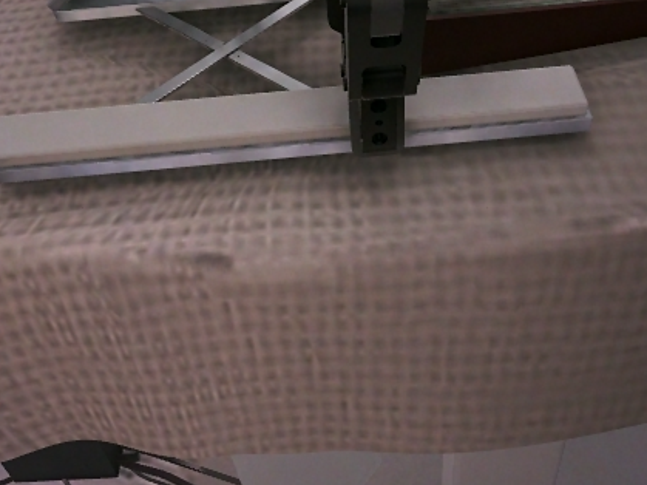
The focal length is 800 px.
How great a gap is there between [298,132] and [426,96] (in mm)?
58

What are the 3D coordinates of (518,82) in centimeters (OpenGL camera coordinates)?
(8.4, 6.9, -34.2)

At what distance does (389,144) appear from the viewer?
1.051 feet

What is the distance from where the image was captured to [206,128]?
335mm

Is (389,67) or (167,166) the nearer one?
(389,67)

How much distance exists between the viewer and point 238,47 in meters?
0.393

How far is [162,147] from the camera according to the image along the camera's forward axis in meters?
0.333

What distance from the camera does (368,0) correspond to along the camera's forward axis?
23.3 cm

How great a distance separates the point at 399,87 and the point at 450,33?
10.8 centimetres

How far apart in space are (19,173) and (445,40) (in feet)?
0.662

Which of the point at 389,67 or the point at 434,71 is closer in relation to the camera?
the point at 389,67

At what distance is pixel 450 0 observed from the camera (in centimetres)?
37.5

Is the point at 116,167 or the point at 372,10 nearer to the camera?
the point at 372,10

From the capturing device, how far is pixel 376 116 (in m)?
0.310

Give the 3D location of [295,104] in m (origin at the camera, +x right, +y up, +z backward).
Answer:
(-0.012, 0.060, -0.343)

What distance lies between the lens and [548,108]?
330mm

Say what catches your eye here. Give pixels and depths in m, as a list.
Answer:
- folded long grey stand (270, 125): 0.333 m

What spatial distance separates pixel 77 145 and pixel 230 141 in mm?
64
